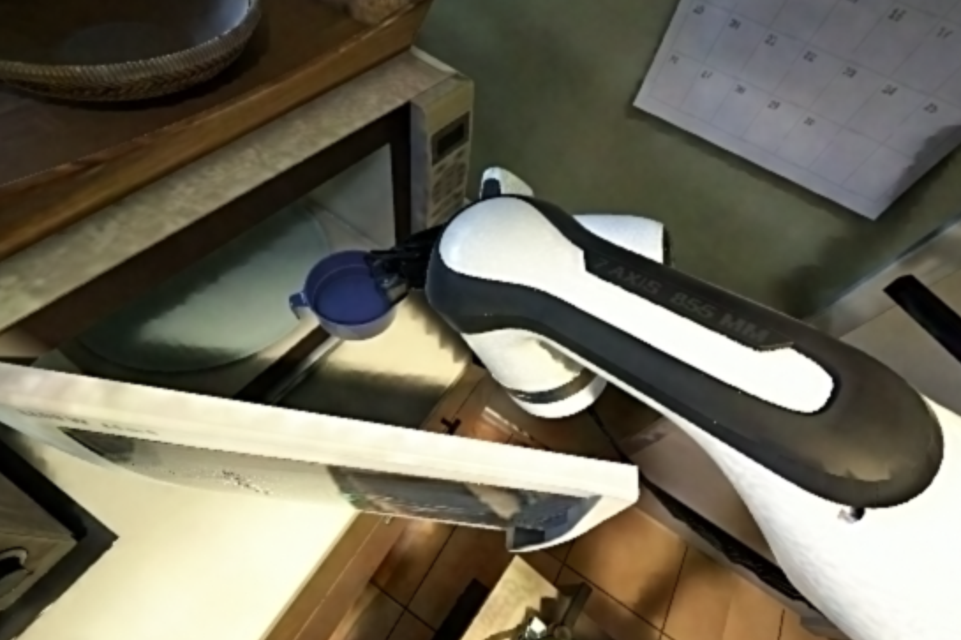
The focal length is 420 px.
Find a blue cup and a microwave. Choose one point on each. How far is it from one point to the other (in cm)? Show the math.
Blue cup: pixel (351, 284), depth ≈ 51.9 cm
Microwave: pixel (180, 312), depth ≈ 53.7 cm
Offset in the image plane ≈ 22.7 cm
Depth offset = 53.7 - 51.9 = 1.8 cm
Straight-line distance = sqrt(offset in the image plane^2 + depth offset^2) = sqrt(22.7^2 + 1.8^2) = 22.8 cm
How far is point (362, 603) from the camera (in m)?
1.223
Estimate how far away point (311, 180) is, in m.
0.404
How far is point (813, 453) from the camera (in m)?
0.147
